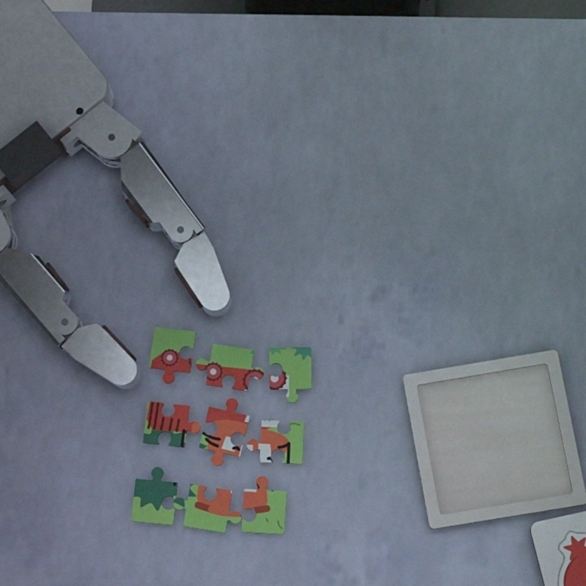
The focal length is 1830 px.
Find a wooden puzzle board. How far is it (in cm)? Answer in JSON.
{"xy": [495, 410], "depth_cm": 125.5}
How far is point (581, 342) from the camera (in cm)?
126.2
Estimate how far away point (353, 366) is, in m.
1.274
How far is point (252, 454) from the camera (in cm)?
126.8
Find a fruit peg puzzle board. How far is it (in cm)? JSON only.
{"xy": [545, 548], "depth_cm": 122.7}
